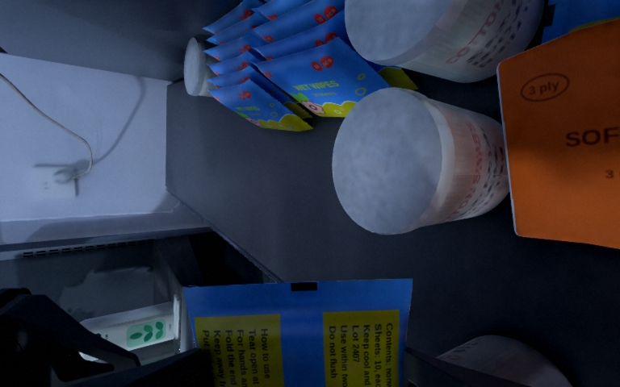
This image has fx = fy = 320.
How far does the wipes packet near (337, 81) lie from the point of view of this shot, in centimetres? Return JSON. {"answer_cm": 22.8}
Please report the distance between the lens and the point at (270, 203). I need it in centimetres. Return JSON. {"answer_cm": 43.1}
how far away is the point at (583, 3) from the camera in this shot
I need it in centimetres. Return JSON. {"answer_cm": 15.0}
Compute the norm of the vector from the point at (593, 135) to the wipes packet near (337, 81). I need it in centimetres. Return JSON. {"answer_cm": 14.9}
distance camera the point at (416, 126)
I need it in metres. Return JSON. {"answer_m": 0.144}
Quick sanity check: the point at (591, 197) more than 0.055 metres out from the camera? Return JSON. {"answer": true}
